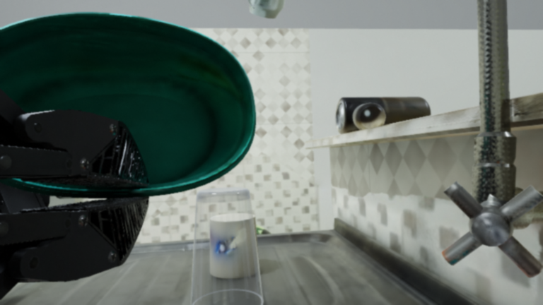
<question>How far the fingers are from the tap at (492, 68)? Answer in centimetres.</question>
<answer>21.6 cm</answer>
